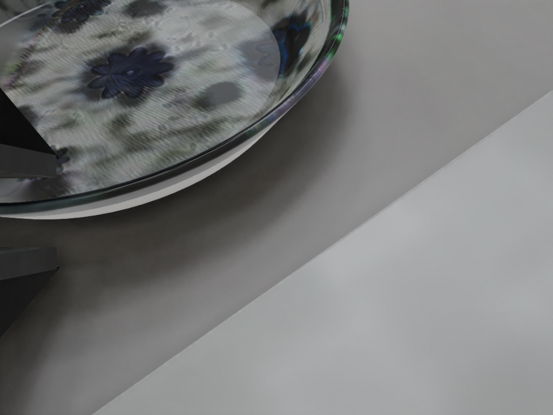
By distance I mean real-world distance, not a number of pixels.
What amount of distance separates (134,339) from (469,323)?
9.1 centimetres

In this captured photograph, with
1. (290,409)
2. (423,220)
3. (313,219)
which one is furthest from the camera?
(313,219)

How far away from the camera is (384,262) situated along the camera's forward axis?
111mm

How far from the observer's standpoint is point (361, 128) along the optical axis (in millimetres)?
202

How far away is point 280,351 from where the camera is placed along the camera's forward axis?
0.331ft

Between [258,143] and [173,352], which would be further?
[258,143]

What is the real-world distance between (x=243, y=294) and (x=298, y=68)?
0.09m

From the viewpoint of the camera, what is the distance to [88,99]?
8.55 inches

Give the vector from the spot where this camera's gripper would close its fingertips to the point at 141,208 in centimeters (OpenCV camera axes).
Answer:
(3.0, -0.1, 2.9)

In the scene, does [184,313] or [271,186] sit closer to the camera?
[184,313]

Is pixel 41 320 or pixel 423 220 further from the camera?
pixel 41 320

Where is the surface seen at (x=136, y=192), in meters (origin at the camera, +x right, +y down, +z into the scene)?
(-0.037, -0.004, 0.152)

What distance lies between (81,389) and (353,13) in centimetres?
18.5

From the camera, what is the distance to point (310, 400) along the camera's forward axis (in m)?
0.10

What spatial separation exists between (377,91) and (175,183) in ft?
0.30

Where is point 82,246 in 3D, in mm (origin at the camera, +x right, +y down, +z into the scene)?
(-60, 12, 178)

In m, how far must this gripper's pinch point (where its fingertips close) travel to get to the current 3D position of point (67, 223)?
0.03

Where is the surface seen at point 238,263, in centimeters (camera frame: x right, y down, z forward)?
(-1.1, 1.6, 16.9)

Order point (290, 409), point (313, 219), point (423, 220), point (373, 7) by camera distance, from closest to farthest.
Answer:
point (290, 409), point (423, 220), point (313, 219), point (373, 7)

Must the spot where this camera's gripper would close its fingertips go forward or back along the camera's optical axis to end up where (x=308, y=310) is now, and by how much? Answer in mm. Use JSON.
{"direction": "back", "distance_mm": 52}

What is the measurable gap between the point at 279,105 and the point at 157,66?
0.275ft

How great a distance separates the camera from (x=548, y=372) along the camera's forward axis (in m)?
0.09

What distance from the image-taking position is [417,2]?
0.824ft

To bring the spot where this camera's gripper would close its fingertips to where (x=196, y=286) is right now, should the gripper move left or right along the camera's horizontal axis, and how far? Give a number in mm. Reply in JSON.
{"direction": "right", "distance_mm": 50}

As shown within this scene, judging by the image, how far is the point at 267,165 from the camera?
194 mm

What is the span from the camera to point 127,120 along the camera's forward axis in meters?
0.21

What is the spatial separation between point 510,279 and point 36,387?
11.8 centimetres
